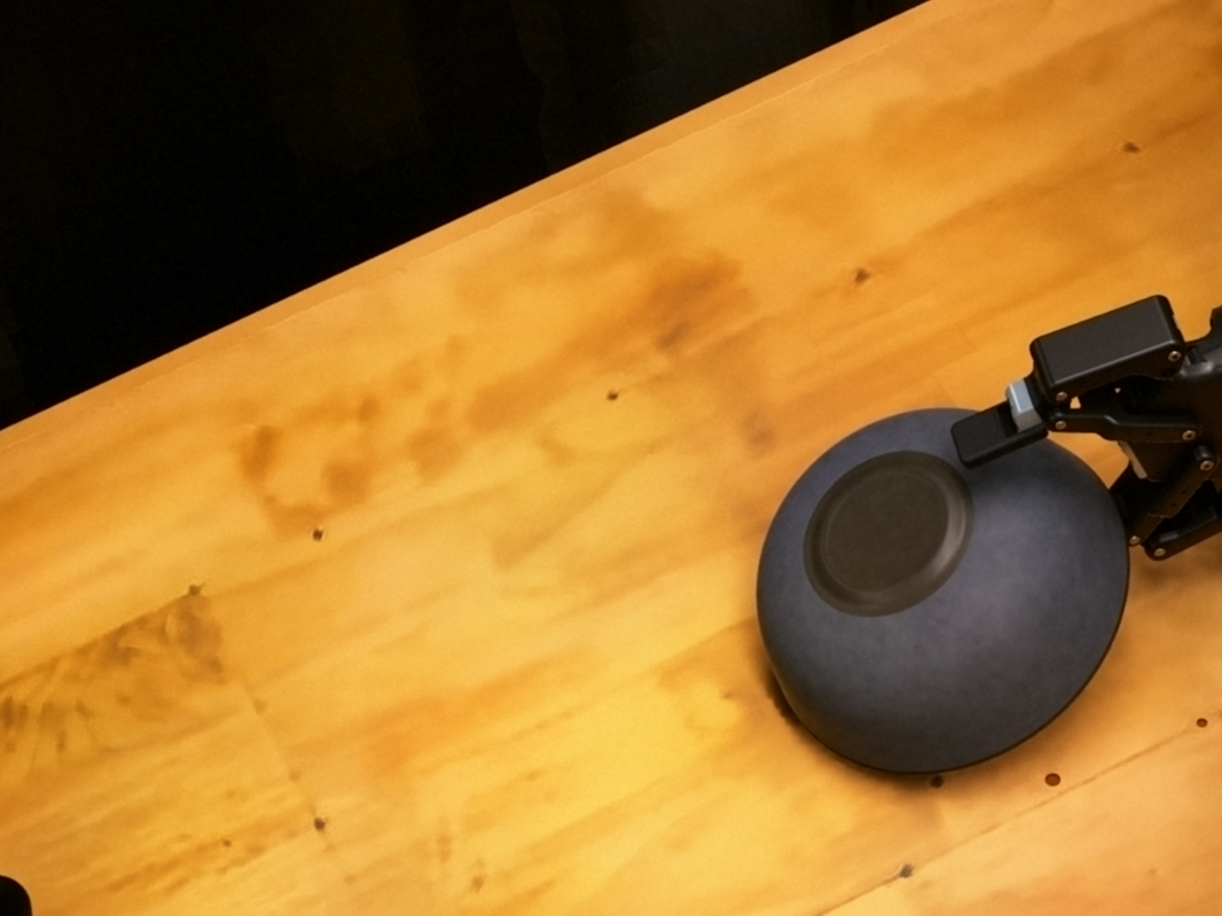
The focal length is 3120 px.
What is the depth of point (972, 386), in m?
1.493
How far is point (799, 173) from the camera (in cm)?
159.7
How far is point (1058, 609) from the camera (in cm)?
130.5
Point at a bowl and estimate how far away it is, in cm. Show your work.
Position in the image: (893, 659)
Endpoints: (769, 526), (1102, 662)
Size in the image = √((1102 - 769)² + (662 - 526)²) = 360 px
True size ≈ 15.7 cm
Distance = focal length × true size / size in the image = 3120 × 15.7 / 360 = 136.1 cm
